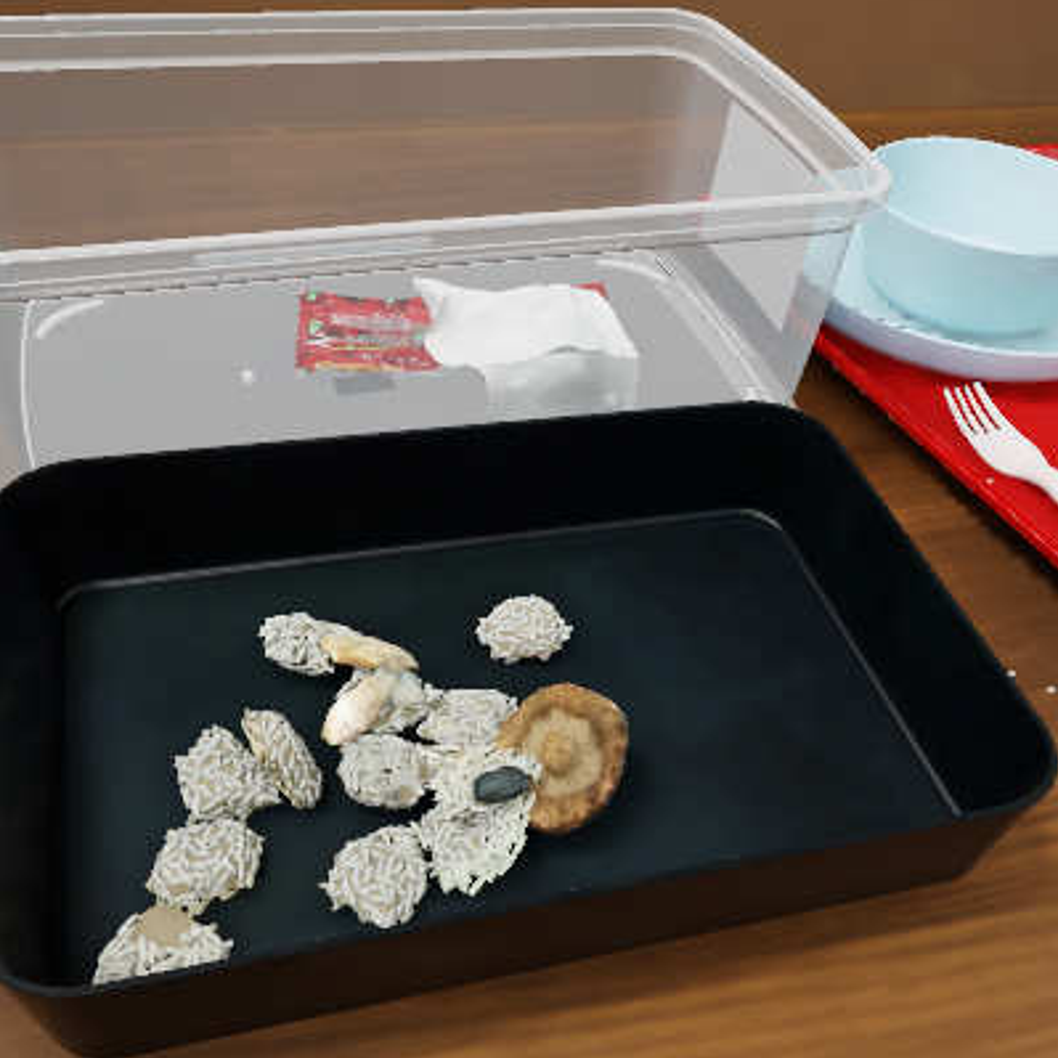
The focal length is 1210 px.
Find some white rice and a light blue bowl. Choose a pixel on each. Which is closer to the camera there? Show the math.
White rice: pixel (205, 852), depth ≈ 31.3 cm
Light blue bowl: pixel (958, 261), depth ≈ 51.7 cm
Depths: 31.3 < 51.7
Closer to the camera: white rice
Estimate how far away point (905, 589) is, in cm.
38.1
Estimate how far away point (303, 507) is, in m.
0.398
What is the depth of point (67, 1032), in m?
0.265
